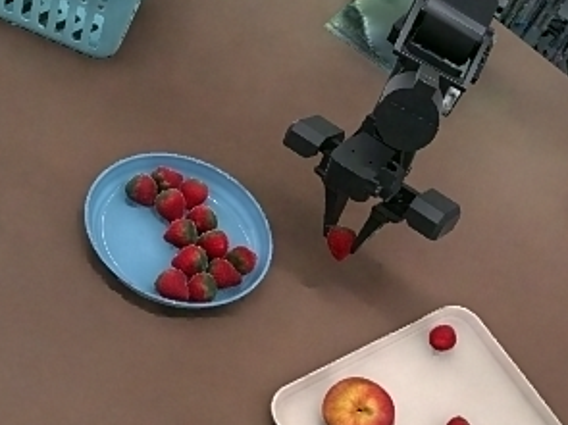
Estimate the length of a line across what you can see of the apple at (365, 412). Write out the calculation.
Physical size ≈ 7.4 cm
Opposite edges: (322, 412), (394, 412)
Apparent size = 394 − 322 = 72 px
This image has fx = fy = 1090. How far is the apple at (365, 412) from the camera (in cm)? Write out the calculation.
Distance = focal length × physical size ÷ apparent size = 1090 × 7.4 ÷ 72 = 112.0 cm
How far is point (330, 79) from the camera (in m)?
1.399
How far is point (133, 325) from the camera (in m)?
1.098
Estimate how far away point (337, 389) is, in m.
1.104
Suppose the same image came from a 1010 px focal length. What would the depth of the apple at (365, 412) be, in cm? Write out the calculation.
Distance = focal length × physical size ÷ apparent size = 1010 × 7.4 ÷ 72 = 103.8 cm
